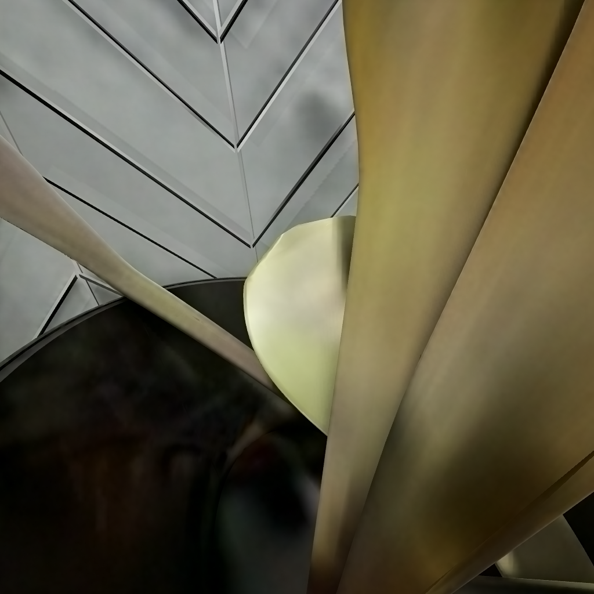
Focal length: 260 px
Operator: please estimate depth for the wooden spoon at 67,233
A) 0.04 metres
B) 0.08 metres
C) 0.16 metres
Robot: B) 0.08 metres
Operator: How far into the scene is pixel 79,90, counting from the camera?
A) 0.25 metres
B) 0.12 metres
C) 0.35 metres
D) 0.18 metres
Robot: D) 0.18 metres
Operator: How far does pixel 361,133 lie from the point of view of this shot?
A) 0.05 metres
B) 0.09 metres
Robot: A) 0.05 metres
